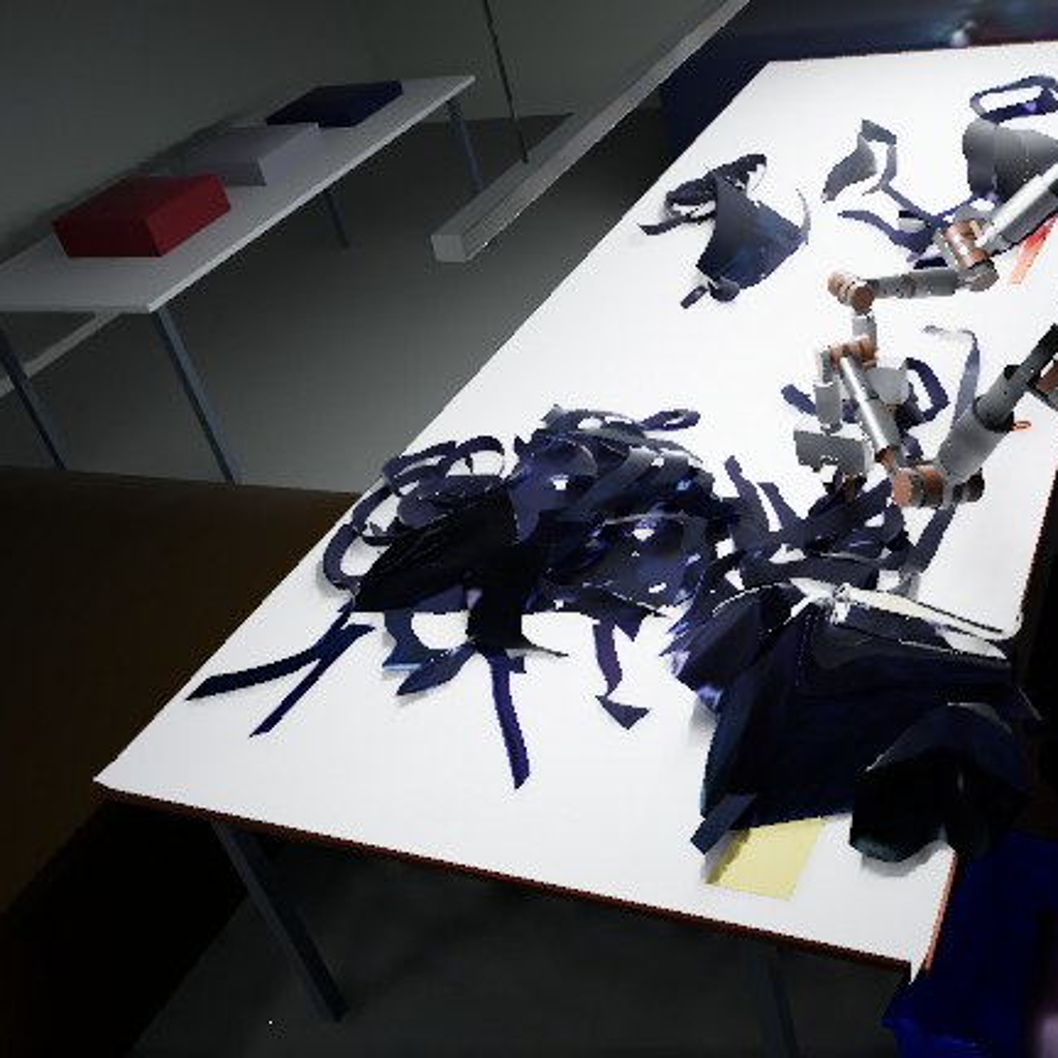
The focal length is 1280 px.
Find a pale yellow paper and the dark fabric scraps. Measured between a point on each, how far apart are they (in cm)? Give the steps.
Pale yellow paper: pixel (767, 853), depth ≈ 181.9 cm
Dark fabric scraps: pixel (755, 251), depth ≈ 344.6 cm
Offset in the image plane ≈ 121.7 cm
Depth offset = 344.6 - 181.9 = 162.7 cm
Distance = √(offset in the image plane² + depth offset²) = √(121.7² + 162.7²) = 203.2 cm
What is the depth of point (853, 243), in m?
3.452
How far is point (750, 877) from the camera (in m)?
1.789
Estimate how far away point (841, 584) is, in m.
2.253
